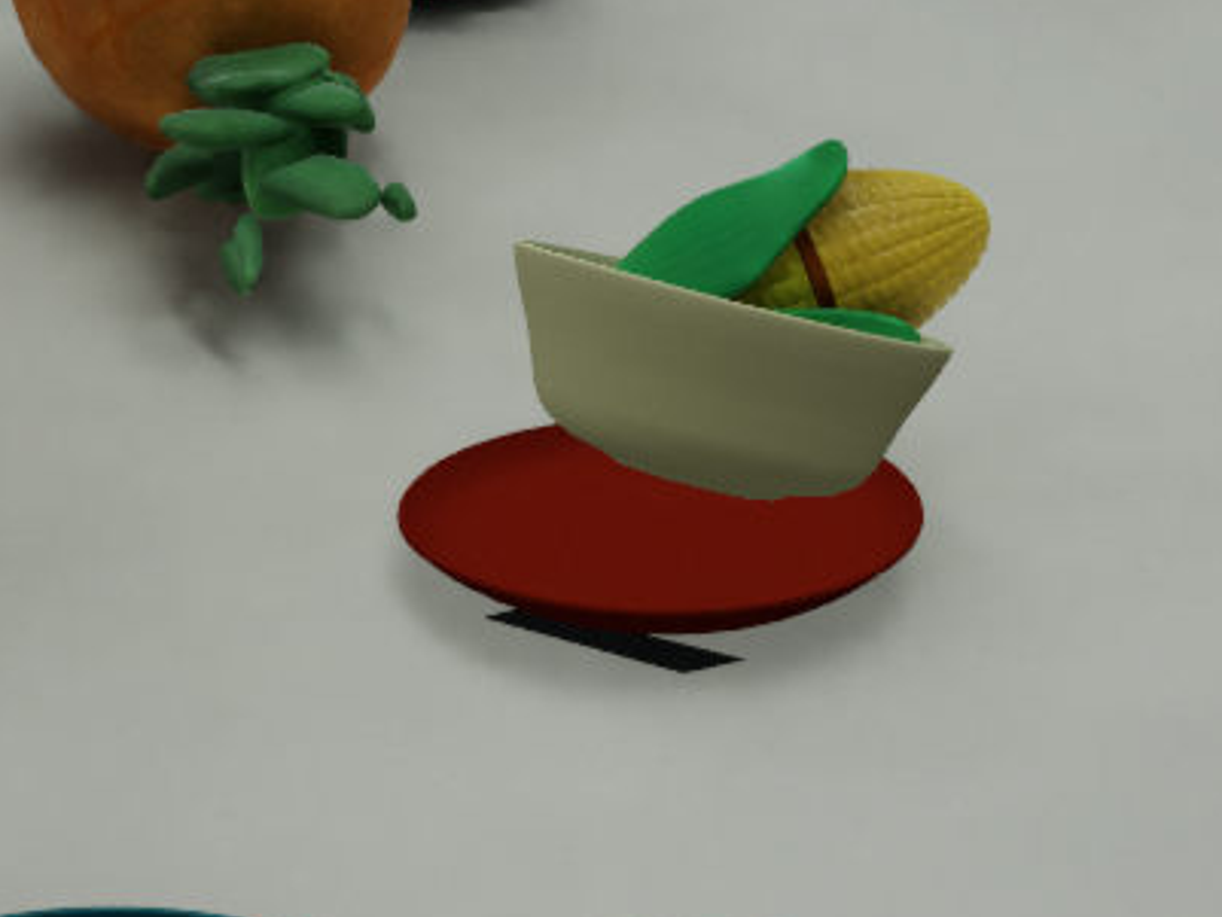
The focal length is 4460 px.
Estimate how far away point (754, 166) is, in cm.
99.1
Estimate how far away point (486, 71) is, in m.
1.04
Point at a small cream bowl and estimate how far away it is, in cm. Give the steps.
Pixel: (696, 351)
Edge pixels: (530, 339), (895, 433)
Size in pixels = √((895 - 530)² + (433 - 339)²) = 377 px
Real size ≈ 6.8 cm
Depth = focal length · real size / size in pixels = 4460 · 6.8 / 377 = 80.4 cm
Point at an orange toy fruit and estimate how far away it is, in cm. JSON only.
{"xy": [199, 59], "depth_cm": 93.9}
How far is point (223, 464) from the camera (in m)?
0.85
